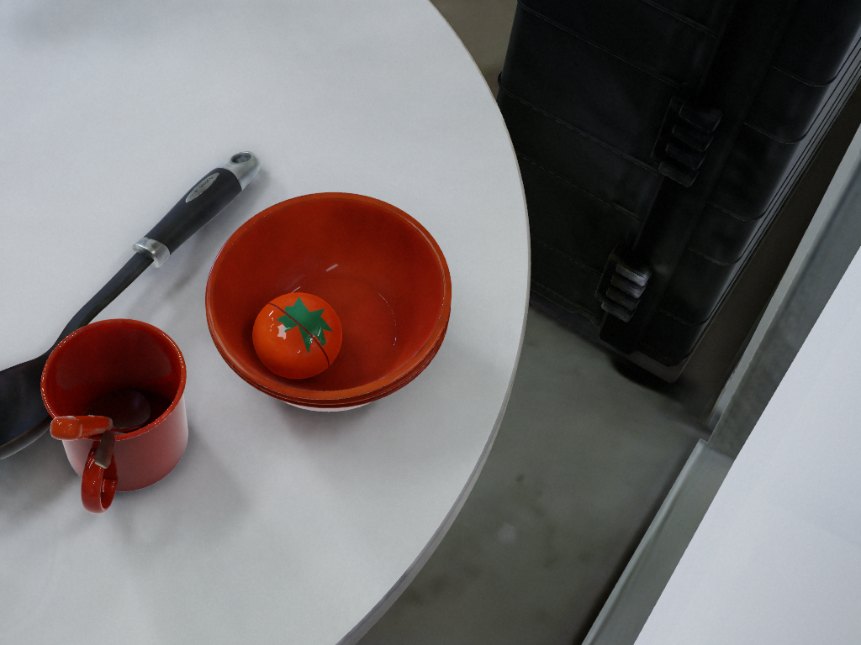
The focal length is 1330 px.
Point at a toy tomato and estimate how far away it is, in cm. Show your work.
Location: (309, 336)
Opposite edges: (252, 335), (342, 335)
Size in the image = 342 - 252 = 90 px
True size ≈ 5.9 cm
Depth = focal length × true size / size in the image = 1330 × 5.9 / 90 = 87.2 cm
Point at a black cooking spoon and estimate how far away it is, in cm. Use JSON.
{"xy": [24, 422], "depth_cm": 88.2}
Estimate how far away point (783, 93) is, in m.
1.33
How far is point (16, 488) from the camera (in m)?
0.86
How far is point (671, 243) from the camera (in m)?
1.56
